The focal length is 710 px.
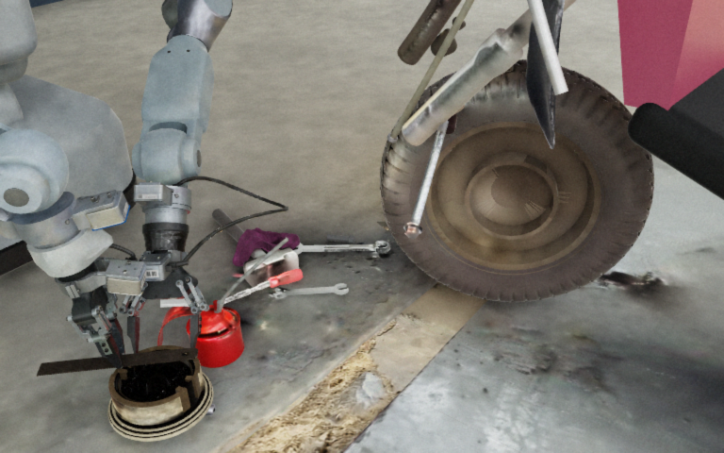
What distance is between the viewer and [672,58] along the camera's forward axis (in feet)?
2.487

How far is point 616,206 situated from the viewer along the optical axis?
3.527ft

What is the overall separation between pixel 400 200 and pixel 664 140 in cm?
44.6

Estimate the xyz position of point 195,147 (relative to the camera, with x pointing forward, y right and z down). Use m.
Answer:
(1.083, -0.253, -0.120)

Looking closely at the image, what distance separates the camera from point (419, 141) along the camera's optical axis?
1037 mm

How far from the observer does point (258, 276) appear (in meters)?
1.296

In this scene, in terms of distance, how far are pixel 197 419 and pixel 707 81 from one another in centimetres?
79.9

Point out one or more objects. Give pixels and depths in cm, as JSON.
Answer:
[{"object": "silver combination spanner", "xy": [374, 246], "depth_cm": 138.7}, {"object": "olive beige cable", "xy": [408, 109], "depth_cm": 103.6}, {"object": "red handled screwdriver", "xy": [285, 279], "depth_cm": 130.3}]

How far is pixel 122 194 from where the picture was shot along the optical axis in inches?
34.53

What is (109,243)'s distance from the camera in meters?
0.919

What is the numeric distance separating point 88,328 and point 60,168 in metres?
0.227

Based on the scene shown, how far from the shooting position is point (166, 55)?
46.40 inches

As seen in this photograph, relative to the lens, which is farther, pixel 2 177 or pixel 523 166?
pixel 523 166

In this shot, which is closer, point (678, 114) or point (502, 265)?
point (678, 114)

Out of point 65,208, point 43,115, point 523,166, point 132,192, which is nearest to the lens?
point 65,208

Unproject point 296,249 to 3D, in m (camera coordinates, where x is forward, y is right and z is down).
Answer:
(1.408, -0.130, 0.046)

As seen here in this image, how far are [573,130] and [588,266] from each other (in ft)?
0.792

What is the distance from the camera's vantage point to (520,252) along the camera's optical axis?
120.0 cm
